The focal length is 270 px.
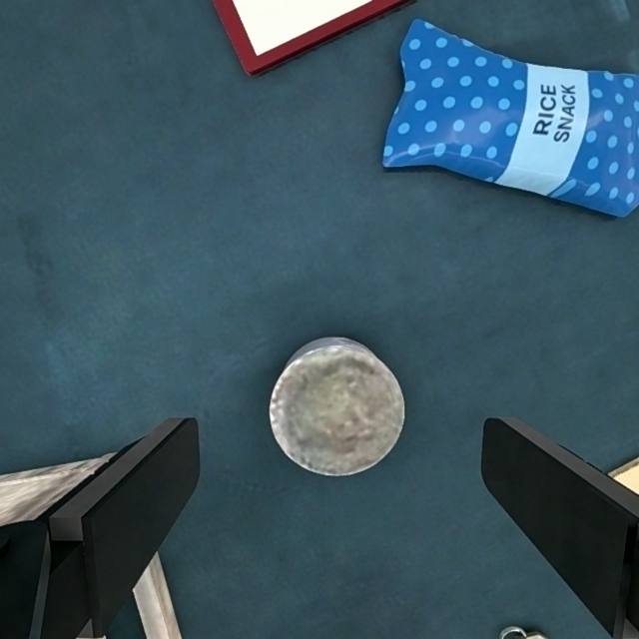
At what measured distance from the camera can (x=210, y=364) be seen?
0.143m

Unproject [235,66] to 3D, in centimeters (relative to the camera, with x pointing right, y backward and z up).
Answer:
(-4.0, -12.7, 12.0)

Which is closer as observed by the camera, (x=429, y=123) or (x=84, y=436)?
(x=429, y=123)

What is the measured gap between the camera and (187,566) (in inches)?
6.12

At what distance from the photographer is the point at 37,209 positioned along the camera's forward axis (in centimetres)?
13.4

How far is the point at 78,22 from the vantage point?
125mm

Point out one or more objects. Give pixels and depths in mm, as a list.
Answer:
- blue snack packet [553, 134]: 115 mm

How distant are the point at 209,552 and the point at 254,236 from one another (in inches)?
7.07

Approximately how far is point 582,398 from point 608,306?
0.167ft

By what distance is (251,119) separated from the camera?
0.426 feet

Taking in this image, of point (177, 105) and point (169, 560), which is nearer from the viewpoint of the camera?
point (177, 105)

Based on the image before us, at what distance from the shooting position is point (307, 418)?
0.116 metres

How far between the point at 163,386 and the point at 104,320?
0.149ft

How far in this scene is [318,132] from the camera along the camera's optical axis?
0.428 feet

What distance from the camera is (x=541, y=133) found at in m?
0.115

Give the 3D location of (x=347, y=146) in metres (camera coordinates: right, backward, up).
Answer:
(0.014, -0.131, 0.085)

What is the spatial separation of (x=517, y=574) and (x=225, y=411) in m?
0.194
